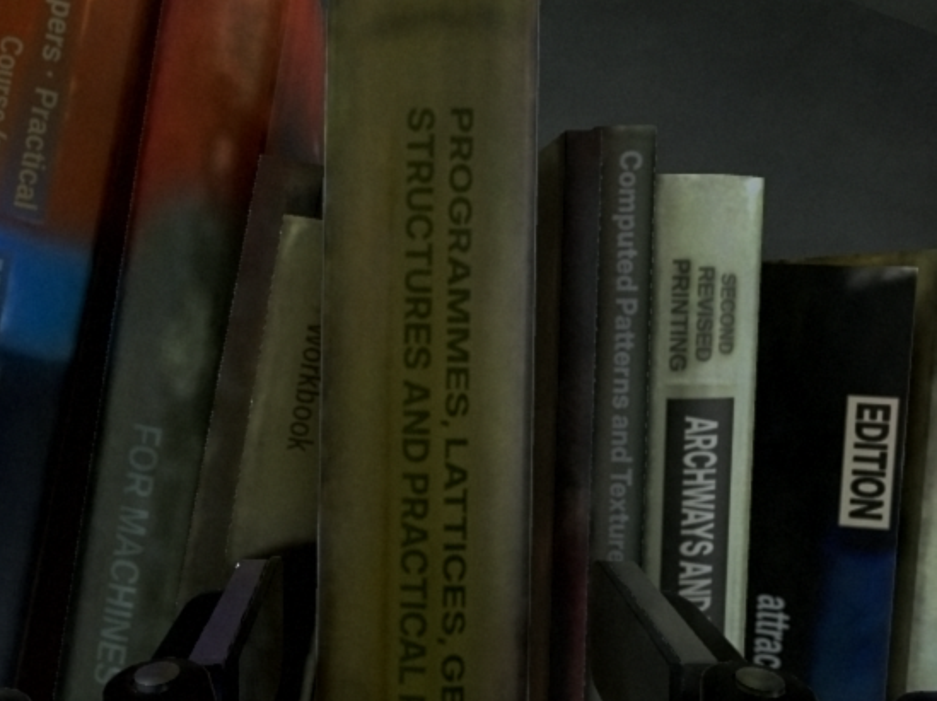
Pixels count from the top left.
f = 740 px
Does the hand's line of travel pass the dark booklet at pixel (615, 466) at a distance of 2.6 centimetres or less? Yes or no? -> no
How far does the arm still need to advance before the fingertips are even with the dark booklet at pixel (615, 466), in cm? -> about 1.9 centimetres
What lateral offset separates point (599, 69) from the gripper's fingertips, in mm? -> 83 millimetres to the right
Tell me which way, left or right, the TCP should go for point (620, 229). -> right
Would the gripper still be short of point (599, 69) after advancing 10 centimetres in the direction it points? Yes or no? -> yes
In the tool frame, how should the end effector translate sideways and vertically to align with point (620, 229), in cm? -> 3.8 centimetres to the right / 6.9 centimetres up
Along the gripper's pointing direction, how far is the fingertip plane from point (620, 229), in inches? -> about 0.8 inches
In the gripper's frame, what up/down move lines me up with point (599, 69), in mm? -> 151 millimetres up
